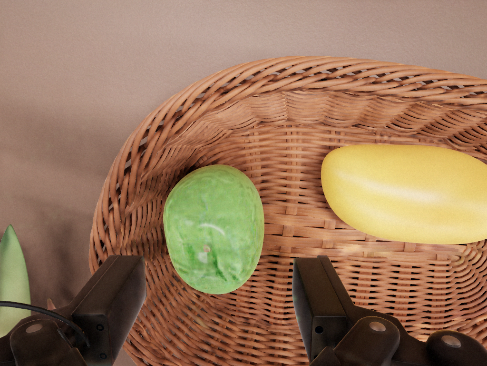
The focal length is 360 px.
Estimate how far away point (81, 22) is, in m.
0.253
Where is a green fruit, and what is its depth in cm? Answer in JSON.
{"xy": [212, 212], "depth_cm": 19.6}
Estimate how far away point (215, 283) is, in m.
0.201
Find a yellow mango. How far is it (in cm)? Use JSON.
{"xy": [431, 191], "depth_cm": 20.9}
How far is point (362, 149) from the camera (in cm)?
22.5
